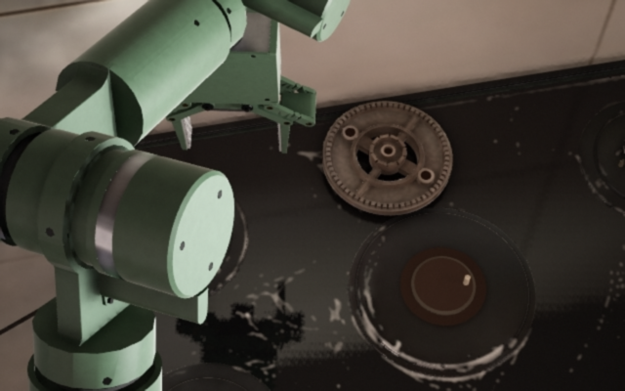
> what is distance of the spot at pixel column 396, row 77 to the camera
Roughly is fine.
1.5 metres
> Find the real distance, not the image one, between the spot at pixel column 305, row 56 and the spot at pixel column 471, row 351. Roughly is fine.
0.4 metres
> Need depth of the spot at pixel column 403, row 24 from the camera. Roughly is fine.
1.4 metres
